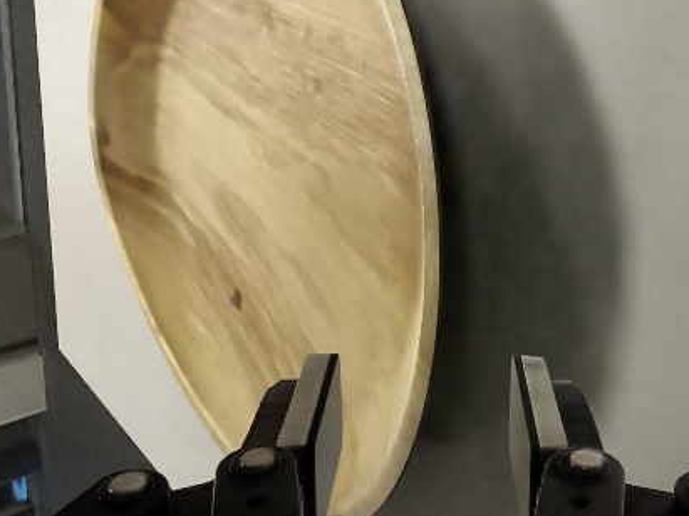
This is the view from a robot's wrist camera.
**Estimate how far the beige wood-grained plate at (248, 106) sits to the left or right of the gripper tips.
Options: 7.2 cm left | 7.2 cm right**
7.2 cm left

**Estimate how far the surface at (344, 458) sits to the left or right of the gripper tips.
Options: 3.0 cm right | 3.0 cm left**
3.0 cm left

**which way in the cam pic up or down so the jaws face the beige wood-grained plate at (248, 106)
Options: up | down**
up

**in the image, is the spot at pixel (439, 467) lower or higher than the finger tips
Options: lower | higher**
lower

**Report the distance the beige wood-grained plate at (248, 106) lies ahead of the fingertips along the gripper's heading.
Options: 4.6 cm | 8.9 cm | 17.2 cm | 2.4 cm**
17.2 cm

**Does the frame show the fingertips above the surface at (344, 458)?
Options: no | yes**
yes

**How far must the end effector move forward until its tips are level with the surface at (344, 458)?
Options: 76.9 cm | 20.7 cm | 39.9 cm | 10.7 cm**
10.7 cm

